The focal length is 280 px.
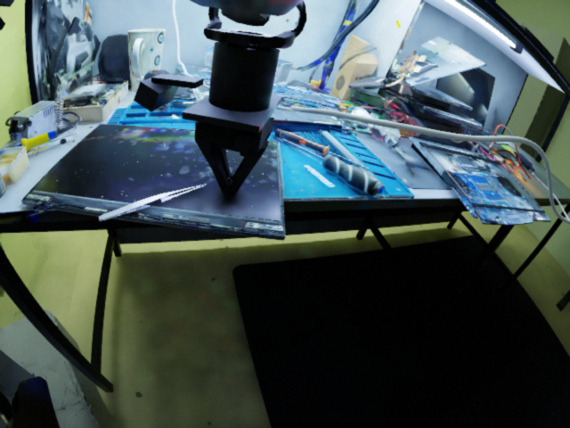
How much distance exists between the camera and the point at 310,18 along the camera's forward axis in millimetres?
717

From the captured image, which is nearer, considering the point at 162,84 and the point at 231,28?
the point at 162,84

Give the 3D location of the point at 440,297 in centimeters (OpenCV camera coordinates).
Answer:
(80.3, 43.0, 126.2)

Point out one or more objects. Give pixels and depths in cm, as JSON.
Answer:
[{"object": "grey striped screwdriver", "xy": [370, 185], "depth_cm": 35.5}]

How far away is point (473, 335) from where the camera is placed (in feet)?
3.57

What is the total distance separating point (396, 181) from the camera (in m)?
0.43

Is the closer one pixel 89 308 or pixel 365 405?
pixel 365 405

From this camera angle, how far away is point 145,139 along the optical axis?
1.204 feet

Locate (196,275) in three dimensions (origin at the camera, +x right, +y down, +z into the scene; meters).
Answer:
(-0.372, 0.256, 1.125)

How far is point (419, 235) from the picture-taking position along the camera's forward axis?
1.65 meters

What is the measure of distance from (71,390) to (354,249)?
1351 millimetres

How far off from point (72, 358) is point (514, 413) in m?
1.67

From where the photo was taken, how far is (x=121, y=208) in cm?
24.9

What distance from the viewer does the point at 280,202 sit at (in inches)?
12.28

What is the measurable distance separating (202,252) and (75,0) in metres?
1.08

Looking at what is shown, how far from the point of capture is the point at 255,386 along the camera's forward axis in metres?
0.81

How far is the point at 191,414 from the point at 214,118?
0.88m
